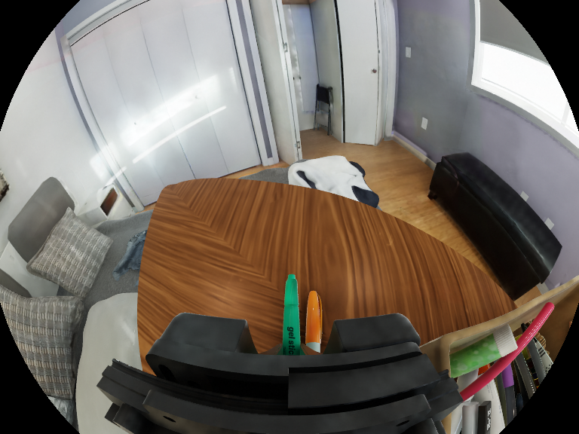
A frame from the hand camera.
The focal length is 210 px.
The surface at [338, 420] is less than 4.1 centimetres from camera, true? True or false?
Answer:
true
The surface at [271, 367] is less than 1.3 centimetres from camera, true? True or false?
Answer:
false
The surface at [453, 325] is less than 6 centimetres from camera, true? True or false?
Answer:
false
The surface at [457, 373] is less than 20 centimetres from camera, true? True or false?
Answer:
true
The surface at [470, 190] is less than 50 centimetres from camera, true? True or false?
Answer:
false
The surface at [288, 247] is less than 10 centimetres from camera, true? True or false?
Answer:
false
